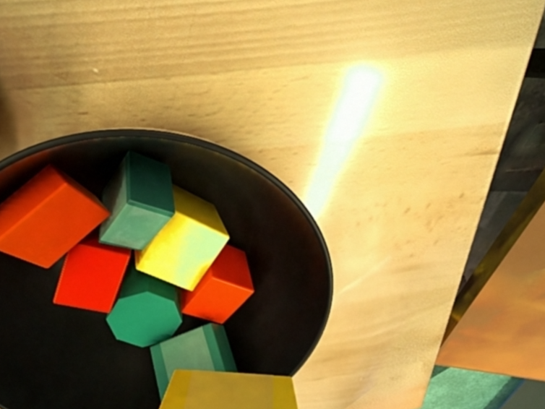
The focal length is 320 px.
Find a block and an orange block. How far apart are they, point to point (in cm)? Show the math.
Block: at (139, 187), depth ≈ 14.2 cm
Orange block: at (57, 196), depth ≈ 12.4 cm
Offset in the image plane ≈ 2.7 cm
Depth offset = 14.2 − 12.4 = 1.8 cm
Distance = √(offset in the image plane² + depth offset²) = √(2.7² + 1.8²) = 3.2 cm
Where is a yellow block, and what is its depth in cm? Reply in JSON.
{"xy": [188, 230], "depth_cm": 15.8}
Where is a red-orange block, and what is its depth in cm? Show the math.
Pixel: (218, 295)
Edges: (191, 314), (247, 261)
Span in pixels = √((247 − 191)² + (314 − 261)²) = 77 px
Physical span ≈ 4.3 cm
Distance from the camera = focal length × physical span / span in pixels = 320 × 4.3 / 77 = 17.9 cm
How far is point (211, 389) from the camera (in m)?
0.101
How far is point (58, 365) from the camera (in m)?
0.182
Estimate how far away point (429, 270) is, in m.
0.243
